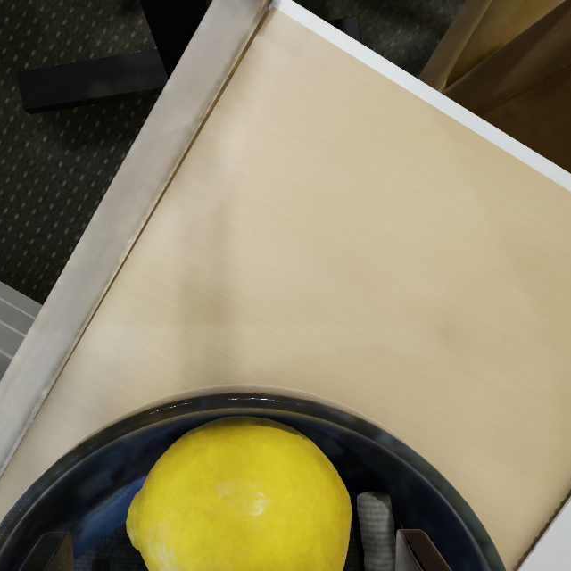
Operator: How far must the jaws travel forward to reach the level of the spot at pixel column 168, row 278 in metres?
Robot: 0.071m
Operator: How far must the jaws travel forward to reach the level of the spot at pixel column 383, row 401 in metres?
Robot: 0.071m
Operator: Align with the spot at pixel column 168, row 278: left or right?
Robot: left
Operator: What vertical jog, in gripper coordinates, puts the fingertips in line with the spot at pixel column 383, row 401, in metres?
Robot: 0.015m up
